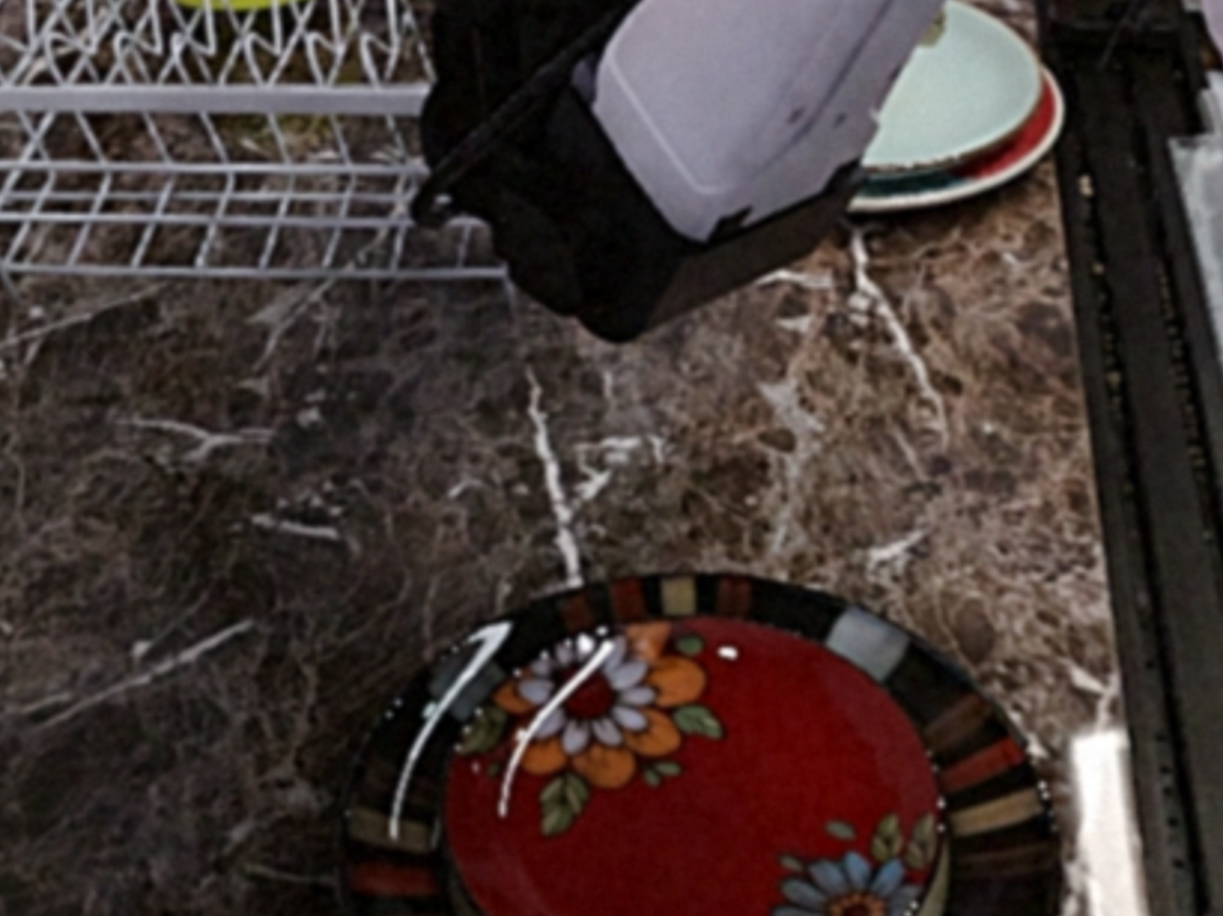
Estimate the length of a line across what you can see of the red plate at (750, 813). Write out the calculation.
True size ≈ 15.9 cm
Edges: (439, 816), (945, 816)
Apparent size = 945 - 439 = 506 px
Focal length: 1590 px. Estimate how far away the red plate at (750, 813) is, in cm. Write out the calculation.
Distance from the camera = focal length * true size / apparent size = 1590 * 15.9 / 506 = 50.0 cm
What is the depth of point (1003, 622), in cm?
59.6
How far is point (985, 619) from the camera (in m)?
0.597
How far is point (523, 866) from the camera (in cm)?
50.1
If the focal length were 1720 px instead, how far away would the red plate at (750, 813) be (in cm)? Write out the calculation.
Distance from the camera = focal length * true size / apparent size = 1720 * 15.9 / 506 = 54.0 cm
